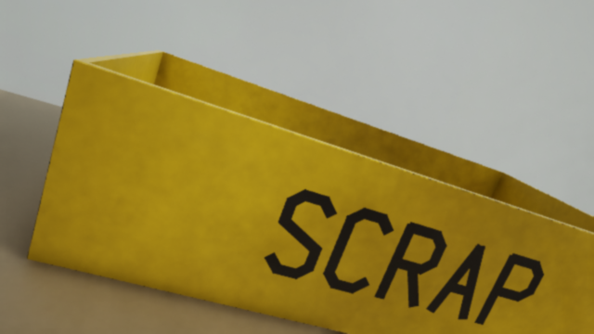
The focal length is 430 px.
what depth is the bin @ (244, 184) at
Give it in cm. 12.7 centimeters
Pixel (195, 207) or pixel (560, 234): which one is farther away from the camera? Pixel (560, 234)
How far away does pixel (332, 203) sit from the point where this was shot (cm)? 13.3 centimeters
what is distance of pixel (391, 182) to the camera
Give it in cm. 13.3 centimeters
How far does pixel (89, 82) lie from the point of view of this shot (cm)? 11.3 centimeters
